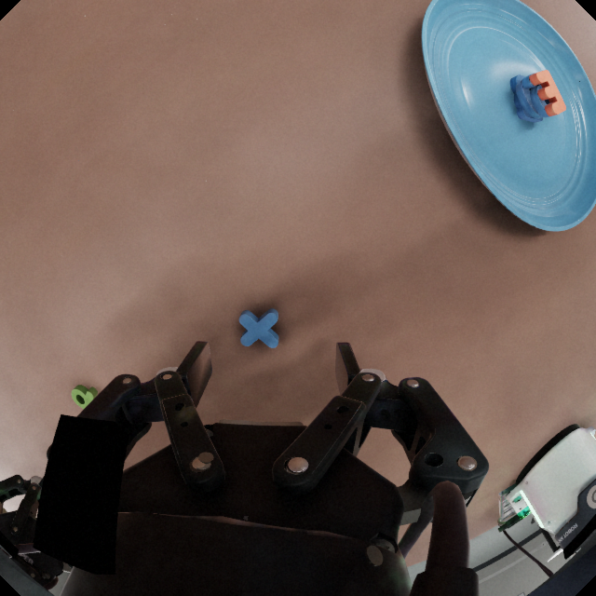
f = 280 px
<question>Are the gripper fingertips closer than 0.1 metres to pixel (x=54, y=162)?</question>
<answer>No.</answer>
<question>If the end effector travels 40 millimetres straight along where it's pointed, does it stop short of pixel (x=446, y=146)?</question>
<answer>No.</answer>
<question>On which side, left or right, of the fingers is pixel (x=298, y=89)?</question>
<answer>Right.</answer>
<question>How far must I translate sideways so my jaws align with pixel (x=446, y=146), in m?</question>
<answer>0.111 metres to the right.</answer>
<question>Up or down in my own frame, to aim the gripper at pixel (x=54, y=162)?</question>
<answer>Up.</answer>
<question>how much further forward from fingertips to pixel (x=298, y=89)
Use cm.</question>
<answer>1.7 centimetres.</answer>
